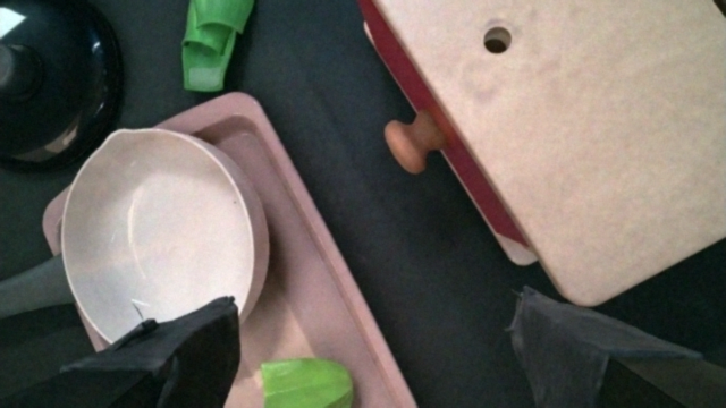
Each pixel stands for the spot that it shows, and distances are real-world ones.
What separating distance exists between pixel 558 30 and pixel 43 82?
27.2 cm

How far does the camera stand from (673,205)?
11.6cm

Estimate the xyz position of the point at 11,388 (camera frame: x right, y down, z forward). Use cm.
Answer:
(-21.5, 11.3, 27.5)

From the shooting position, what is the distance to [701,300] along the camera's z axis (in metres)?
0.21

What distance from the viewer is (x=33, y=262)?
273 millimetres

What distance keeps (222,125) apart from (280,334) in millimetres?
118

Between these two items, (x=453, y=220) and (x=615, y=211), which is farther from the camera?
(x=453, y=220)

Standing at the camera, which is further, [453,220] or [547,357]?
[453,220]

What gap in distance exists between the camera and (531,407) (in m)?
0.23

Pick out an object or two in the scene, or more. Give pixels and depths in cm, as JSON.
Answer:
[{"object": "green husk leaf", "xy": [201, 71], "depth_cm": 24.8}]

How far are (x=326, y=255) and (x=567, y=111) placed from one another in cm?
14.2

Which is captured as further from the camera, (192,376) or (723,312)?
(723,312)

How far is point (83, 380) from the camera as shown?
5.5 cm

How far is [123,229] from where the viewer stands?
25.6 cm

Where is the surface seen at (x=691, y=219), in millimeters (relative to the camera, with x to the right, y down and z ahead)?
(85, 4, 116)

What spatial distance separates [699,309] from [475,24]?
7.33 inches

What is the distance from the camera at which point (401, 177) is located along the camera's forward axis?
0.24 metres

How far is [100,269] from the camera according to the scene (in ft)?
0.82
